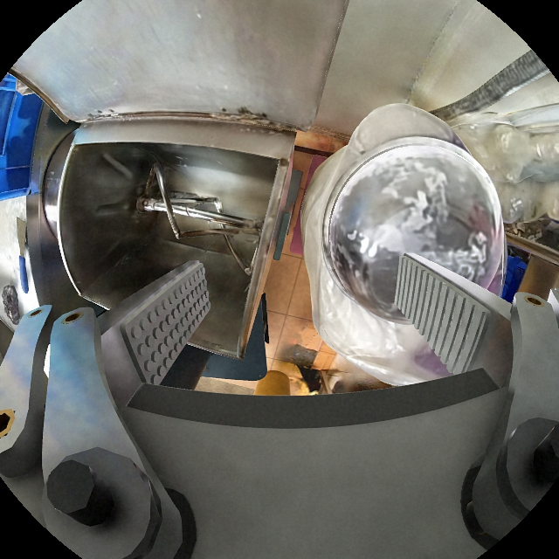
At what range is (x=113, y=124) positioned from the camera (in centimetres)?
24.3

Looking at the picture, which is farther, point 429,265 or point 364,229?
point 364,229

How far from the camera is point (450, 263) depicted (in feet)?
0.435

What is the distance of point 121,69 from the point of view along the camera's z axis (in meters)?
0.150

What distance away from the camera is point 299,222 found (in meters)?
0.651

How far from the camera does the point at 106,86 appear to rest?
0.172 metres

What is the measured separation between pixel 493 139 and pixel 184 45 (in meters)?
0.397

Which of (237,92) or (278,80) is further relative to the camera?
(237,92)

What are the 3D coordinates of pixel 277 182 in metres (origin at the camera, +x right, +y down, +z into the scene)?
(-0.002, -0.110, 0.250)

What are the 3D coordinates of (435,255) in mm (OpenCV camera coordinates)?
(105, -16, 135)

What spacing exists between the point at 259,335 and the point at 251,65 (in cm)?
86.9

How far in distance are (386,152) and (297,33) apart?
12.4 centimetres

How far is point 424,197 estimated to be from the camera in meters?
0.122

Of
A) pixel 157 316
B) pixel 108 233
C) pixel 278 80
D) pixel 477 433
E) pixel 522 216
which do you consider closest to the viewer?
pixel 477 433

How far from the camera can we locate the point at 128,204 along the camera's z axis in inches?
18.76

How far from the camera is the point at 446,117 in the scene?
0.203m
